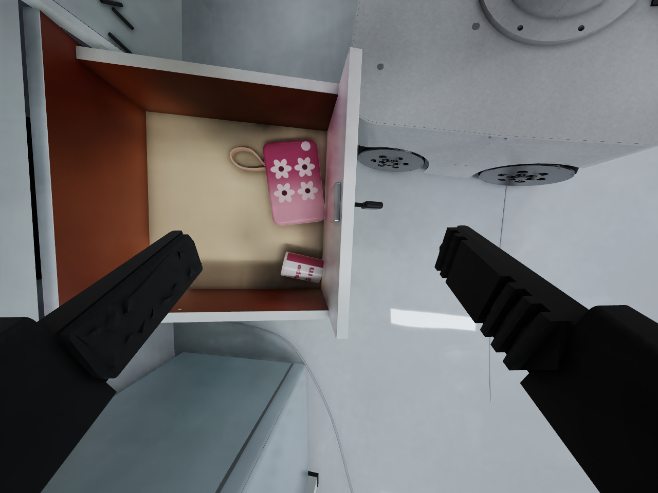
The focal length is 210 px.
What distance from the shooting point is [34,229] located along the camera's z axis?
0.394 m

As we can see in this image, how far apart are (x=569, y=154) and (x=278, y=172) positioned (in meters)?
0.546

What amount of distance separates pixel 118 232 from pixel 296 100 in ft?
0.959

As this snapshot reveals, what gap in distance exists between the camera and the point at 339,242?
0.225 meters

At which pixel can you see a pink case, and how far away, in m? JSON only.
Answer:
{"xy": [286, 173], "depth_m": 0.326}

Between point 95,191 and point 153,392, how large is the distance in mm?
734

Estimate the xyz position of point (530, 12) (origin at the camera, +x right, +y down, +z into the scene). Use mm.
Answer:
(330, -384, 341)

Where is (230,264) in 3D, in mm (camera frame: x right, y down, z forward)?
(-166, 30, 353)

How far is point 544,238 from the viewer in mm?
640

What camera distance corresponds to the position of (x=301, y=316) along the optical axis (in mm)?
275

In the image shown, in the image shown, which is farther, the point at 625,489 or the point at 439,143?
the point at 439,143

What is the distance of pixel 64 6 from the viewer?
194 mm

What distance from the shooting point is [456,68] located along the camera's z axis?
37.8cm

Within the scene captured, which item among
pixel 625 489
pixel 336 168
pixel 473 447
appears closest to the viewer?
pixel 625 489

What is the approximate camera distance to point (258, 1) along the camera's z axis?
0.748 m

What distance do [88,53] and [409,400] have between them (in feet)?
3.515

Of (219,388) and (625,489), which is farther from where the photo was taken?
(219,388)

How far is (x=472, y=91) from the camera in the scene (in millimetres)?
376
